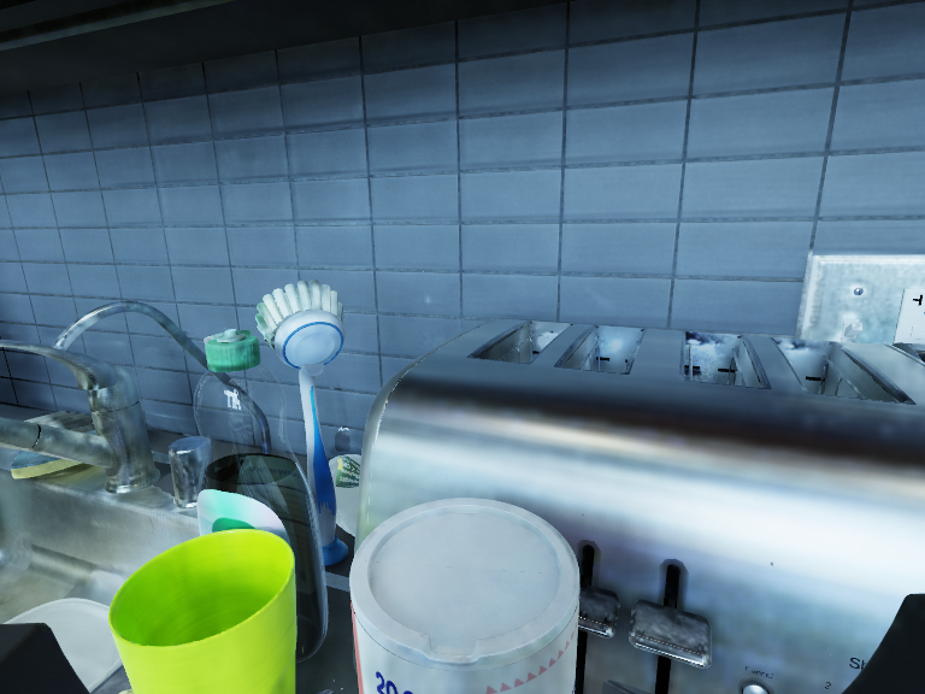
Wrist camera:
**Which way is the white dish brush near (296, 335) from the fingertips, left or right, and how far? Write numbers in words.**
Left eleven centimetres.

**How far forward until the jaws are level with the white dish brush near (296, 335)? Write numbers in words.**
Twenty-one centimetres.

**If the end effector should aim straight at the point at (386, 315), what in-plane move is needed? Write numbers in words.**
Left seven centimetres, up two centimetres.

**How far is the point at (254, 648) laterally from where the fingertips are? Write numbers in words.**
Left ten centimetres.

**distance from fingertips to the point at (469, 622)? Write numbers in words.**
Two centimetres.

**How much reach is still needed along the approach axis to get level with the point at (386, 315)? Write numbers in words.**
Forty-three centimetres.

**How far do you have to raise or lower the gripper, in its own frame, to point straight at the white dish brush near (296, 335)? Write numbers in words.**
Up five centimetres.

